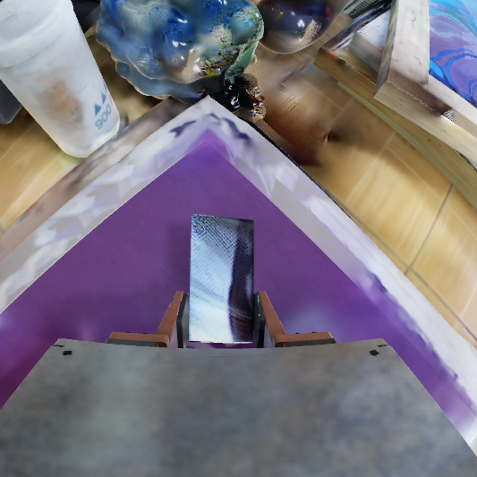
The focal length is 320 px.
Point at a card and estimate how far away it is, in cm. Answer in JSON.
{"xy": [229, 319], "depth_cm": 19.2}
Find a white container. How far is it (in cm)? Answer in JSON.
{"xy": [61, 76], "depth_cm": 22.5}
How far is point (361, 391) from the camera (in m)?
0.09
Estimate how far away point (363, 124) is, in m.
0.39
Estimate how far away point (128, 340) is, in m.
0.13
